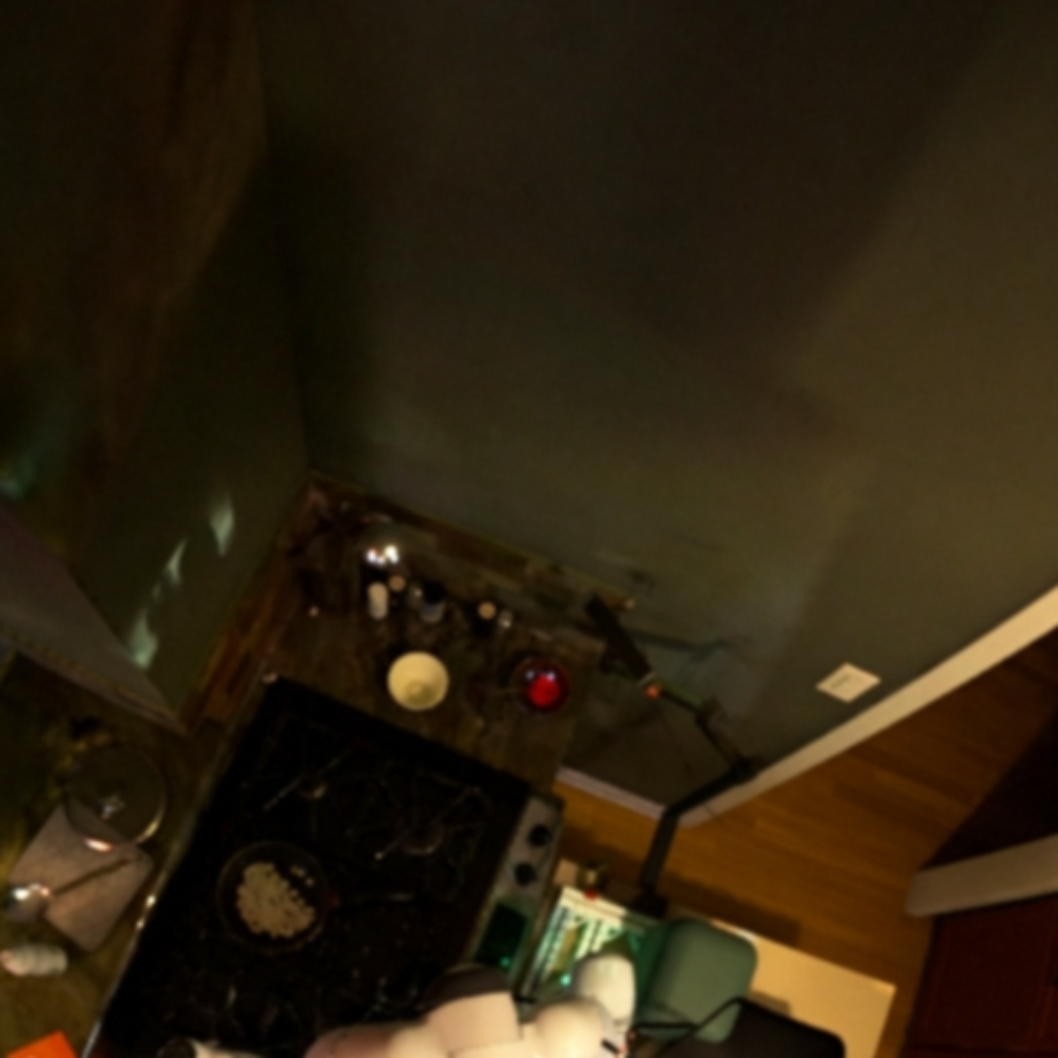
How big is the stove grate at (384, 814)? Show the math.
Physical span ≈ 45.5 cm
Edges: (256, 758), (474, 853)
Apparent span = √((474 - 256)² + (853 - 758)²) = 238 px
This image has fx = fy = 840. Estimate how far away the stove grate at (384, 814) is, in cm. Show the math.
Distance from the camera = focal length · physical span / apparent span = 840 · 45.5 / 238 = 160.6 cm
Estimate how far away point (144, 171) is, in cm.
67.4
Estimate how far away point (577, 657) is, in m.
1.72
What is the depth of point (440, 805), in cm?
159.6
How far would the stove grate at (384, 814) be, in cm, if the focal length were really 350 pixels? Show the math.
Distance from the camera = focal length · physical span / apparent span = 350 · 45.5 / 238 = 66.9 cm
